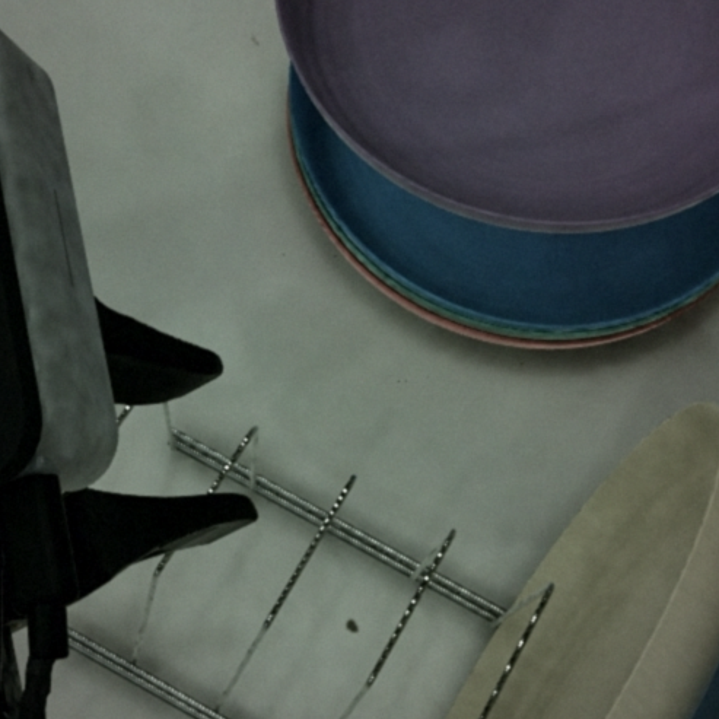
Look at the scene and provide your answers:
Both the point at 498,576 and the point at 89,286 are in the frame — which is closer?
the point at 89,286

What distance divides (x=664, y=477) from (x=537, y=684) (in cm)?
9.0

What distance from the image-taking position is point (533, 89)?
0.656 metres

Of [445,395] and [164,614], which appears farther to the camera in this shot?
[445,395]

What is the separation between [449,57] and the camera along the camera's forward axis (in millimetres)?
661

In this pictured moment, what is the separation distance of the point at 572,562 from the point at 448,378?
3.86 inches

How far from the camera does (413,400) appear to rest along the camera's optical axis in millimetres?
700

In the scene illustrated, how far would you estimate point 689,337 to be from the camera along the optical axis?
28.38 inches

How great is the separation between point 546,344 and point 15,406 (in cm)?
40.7

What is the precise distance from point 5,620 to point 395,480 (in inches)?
12.75

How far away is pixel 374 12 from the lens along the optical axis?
66.9 centimetres

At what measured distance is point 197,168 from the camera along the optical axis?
0.734m

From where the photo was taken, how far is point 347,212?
70.2 centimetres

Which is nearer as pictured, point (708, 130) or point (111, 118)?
point (708, 130)

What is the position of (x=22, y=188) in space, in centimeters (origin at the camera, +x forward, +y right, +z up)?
(31.3, -5.8, 3.0)

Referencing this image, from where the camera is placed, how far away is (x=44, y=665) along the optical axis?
29.5cm

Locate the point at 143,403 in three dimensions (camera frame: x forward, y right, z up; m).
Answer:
(0.448, -0.054, -0.011)
